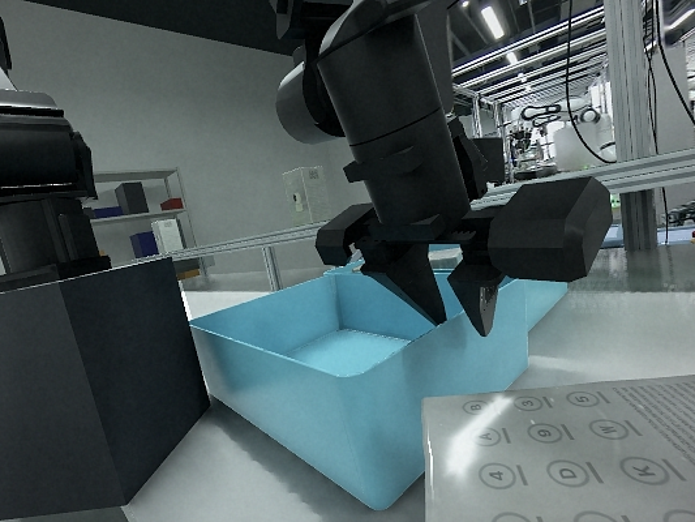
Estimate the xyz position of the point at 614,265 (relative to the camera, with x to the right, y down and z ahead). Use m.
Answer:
(0.480, 0.008, 0.642)

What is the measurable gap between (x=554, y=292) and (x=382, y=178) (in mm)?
420

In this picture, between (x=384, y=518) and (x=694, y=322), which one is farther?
(x=694, y=322)

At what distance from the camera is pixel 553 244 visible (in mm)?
154

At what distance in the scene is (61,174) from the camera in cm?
30.1

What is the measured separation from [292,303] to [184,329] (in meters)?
0.18

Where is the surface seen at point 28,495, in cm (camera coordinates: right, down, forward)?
(-24.8, 18.1, 27.3)

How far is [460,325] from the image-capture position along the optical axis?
266 mm

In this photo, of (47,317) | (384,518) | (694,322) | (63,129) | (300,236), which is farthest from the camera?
(300,236)

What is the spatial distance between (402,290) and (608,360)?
9.28 inches

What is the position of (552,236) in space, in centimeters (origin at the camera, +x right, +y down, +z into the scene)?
(8.9, -1.1, 15.5)

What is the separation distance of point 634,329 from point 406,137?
1.230 feet

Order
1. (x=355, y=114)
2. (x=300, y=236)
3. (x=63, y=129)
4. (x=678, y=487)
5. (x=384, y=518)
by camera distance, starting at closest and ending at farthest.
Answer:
1. (x=678, y=487)
2. (x=355, y=114)
3. (x=384, y=518)
4. (x=63, y=129)
5. (x=300, y=236)

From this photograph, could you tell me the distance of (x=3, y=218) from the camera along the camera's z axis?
287 millimetres

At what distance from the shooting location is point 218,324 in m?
0.46

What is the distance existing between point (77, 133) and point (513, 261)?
367 mm

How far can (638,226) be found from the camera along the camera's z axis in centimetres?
70.5

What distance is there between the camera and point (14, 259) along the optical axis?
292 mm

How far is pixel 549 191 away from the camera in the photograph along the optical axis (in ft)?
0.59

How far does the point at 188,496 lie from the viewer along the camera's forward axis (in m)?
0.27

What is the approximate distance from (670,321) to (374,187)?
0.40 metres

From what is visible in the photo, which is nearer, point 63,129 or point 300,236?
point 63,129
